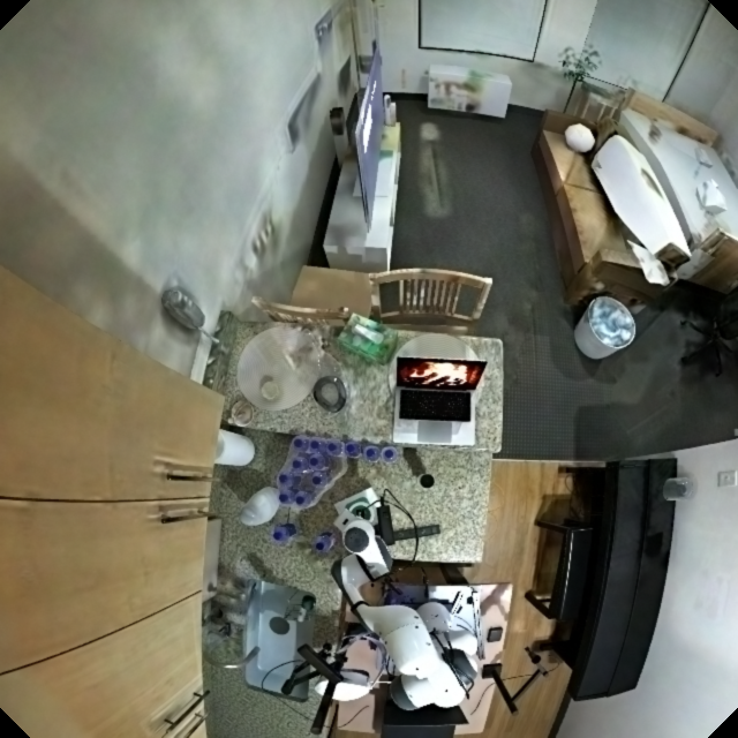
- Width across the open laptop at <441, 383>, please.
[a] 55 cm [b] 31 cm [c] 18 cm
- b
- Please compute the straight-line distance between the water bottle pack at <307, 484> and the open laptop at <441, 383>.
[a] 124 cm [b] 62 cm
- b
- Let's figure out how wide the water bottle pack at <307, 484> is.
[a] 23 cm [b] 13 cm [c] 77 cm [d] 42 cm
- a
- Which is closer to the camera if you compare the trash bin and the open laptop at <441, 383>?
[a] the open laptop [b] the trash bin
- a
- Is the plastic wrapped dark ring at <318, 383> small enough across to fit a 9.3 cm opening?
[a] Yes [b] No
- b
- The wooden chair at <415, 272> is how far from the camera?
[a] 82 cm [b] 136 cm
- b
